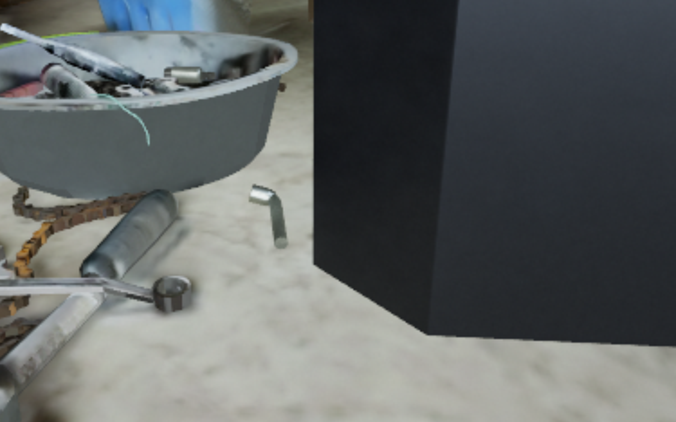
Prompt: Need depth of the long ring spanner at (x=161, y=296) from the camera. (in millimetres)
Response: 459 mm

Prompt: Need depth of the spot at pixel (x=568, y=181) from the camera. (in millimetres)
Response: 347 mm

Prompt: Need depth of the spot at pixel (x=577, y=146) from the camera. (in millimetres)
Response: 339 mm

Prompt: Need depth of the spot at pixel (x=646, y=47) from the camera. (in millimetres)
Response: 317 mm

Prompt: Need depth of the spot at pixel (x=455, y=35) from the camera. (in millimetres)
Response: 316 mm

